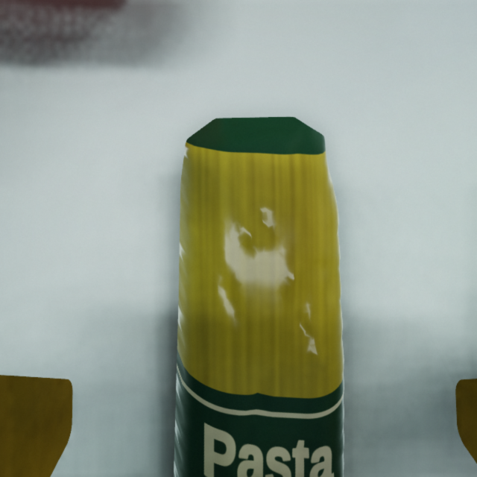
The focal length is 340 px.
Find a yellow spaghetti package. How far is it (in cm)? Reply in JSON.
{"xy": [255, 265], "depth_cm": 15.3}
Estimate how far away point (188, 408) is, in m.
0.152
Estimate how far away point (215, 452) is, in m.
0.144
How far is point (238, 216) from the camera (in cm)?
15.5
